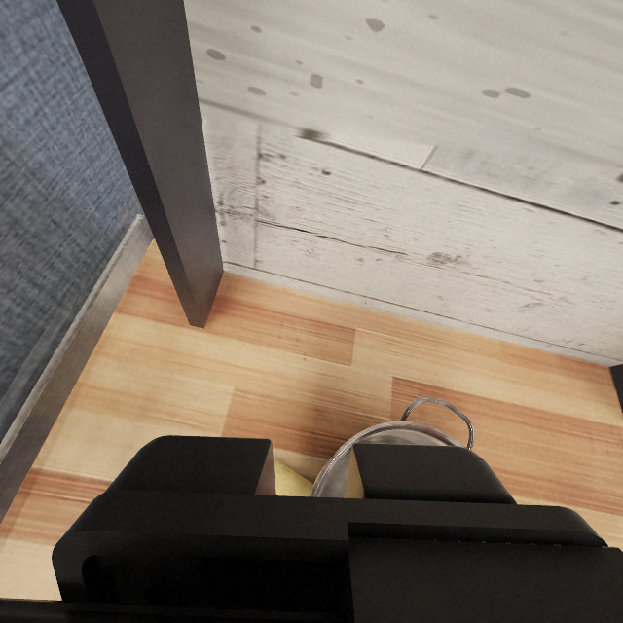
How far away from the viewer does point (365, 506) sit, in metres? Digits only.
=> 0.03
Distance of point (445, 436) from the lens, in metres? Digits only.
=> 0.15
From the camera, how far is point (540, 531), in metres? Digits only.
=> 0.03
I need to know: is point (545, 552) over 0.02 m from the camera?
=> Yes
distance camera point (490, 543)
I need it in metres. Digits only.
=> 0.03
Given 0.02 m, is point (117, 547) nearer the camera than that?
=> No
